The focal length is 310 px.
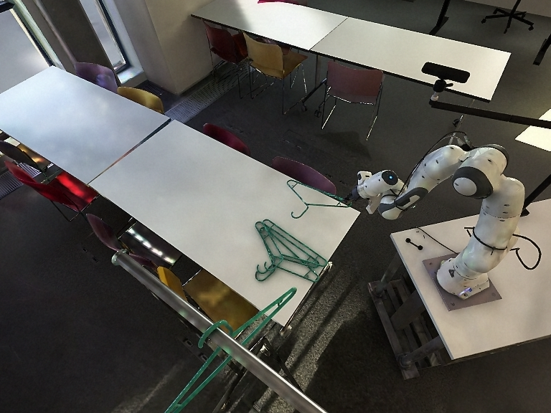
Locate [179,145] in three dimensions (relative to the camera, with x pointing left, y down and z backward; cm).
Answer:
(65.4, -41.4, -209.4)

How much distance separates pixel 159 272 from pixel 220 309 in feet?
1.441

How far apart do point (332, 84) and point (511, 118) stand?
174.6 cm

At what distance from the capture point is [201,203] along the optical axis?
5.893 feet

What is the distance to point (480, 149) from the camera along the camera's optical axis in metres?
1.011

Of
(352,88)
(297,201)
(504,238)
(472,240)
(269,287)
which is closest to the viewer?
(504,238)

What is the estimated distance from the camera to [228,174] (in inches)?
75.52

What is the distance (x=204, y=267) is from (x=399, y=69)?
2.194 metres

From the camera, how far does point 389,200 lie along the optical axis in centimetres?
130.2

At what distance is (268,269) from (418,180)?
781 mm

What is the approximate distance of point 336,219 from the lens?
1686 mm

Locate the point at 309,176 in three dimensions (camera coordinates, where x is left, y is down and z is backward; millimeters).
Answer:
(-216, -189, -1946)

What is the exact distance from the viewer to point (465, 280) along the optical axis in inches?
50.66

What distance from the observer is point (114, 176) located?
195.5cm

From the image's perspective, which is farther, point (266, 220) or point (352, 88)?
point (352, 88)

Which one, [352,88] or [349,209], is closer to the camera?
[349,209]

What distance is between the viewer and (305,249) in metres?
1.588

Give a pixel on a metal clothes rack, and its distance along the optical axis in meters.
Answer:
(246, 357), 0.510 meters
